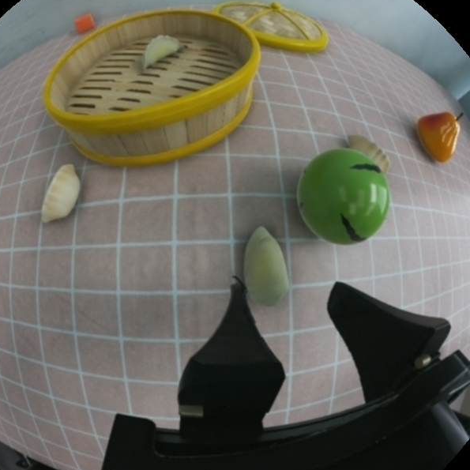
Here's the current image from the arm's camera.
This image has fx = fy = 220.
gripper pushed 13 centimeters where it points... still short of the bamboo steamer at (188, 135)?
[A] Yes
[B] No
B
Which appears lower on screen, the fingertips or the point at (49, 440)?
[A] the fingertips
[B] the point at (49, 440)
B
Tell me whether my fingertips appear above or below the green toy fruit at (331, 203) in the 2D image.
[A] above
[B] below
B
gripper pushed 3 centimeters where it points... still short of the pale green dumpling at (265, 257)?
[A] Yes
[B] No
A
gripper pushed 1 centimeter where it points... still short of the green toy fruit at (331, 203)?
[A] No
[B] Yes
B
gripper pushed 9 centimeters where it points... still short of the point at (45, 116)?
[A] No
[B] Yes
B
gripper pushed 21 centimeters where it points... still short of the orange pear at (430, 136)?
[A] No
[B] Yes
A
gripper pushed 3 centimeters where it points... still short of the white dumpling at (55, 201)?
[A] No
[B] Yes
B
